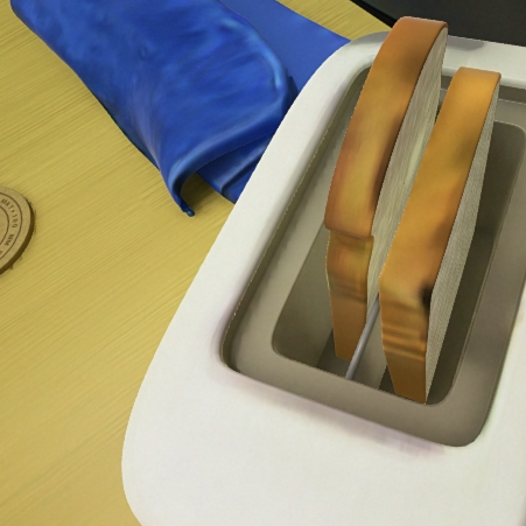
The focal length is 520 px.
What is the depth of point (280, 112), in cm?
39.6
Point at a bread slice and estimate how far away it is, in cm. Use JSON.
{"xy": [435, 233], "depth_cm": 14.3}
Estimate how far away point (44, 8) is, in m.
0.49
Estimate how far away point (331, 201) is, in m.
0.15
